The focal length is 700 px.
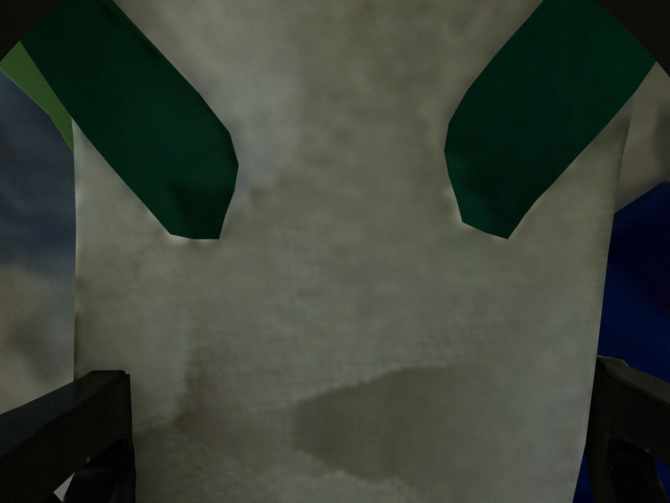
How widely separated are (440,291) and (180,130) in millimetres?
44

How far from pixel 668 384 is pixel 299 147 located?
6.2cm

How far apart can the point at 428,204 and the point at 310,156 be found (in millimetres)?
19

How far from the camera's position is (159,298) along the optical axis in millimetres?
105

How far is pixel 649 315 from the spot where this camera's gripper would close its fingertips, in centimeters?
12.3

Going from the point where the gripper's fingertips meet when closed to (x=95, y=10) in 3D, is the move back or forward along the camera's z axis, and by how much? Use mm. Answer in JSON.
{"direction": "back", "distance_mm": 30}

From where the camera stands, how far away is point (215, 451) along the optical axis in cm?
10.7

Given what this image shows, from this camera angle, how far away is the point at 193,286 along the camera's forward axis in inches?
4.11

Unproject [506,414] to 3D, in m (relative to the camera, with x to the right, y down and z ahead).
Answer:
(0.026, 0.025, 0.107)

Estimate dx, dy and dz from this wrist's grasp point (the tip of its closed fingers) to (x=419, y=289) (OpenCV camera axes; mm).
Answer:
(8, -17, -12)

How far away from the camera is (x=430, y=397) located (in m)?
0.106

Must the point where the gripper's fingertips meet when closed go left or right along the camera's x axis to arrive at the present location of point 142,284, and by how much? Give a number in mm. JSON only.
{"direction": "left", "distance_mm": 34}

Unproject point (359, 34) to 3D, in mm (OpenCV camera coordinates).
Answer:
(4, -31, 102)

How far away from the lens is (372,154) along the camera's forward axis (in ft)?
0.339

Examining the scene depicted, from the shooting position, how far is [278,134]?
103 millimetres

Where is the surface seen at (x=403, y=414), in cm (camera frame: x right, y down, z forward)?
(1.0, 2.5, 10.6)

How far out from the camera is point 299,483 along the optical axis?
10.7cm

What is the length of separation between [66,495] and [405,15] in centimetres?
8.5

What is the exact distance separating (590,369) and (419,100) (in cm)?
4.8

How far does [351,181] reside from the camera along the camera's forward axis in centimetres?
10.3

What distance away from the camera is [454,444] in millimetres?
107

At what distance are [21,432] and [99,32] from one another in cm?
4.9
